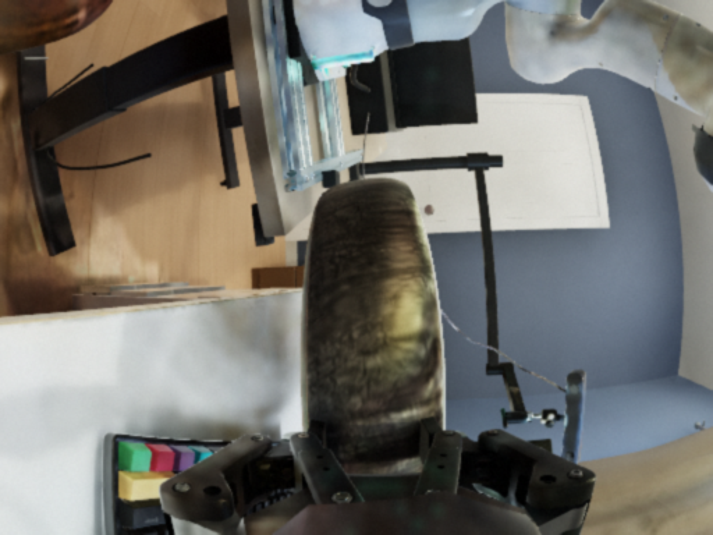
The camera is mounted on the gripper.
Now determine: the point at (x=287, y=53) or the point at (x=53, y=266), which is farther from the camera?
The point at (x=53, y=266).

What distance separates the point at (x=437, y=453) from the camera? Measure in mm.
109 millimetres.

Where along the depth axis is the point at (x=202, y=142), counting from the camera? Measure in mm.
1376 millimetres.

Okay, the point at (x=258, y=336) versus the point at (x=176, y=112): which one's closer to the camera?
The point at (x=258, y=336).

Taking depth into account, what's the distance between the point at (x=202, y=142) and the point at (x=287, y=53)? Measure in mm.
1188 millimetres.

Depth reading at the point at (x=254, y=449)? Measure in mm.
119 millimetres.

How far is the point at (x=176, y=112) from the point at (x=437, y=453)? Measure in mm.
1479 millimetres.

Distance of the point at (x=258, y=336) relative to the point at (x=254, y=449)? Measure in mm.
283 millimetres.

